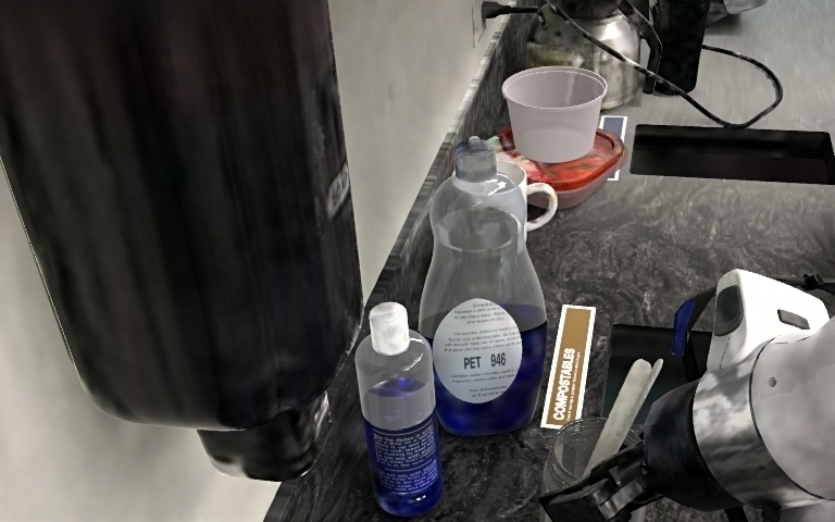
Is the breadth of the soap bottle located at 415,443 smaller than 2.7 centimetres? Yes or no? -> no
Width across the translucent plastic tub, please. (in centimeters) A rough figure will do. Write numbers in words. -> ten centimetres
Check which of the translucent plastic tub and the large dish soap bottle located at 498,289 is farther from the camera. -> the translucent plastic tub
